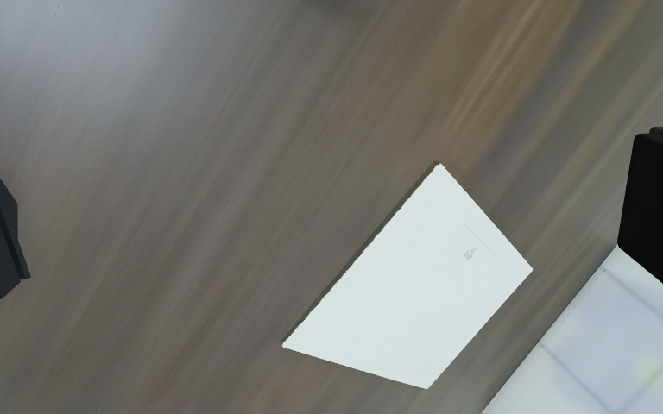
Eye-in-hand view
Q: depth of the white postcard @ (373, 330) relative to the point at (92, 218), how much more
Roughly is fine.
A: 11 cm.
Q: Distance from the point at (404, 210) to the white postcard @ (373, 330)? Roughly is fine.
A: 7 cm.
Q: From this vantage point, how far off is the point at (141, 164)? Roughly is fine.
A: 14 cm.
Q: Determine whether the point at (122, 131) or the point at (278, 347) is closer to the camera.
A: The point at (122, 131).
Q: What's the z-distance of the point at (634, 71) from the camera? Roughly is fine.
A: 26 cm.
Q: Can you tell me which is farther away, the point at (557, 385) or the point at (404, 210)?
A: The point at (557, 385).
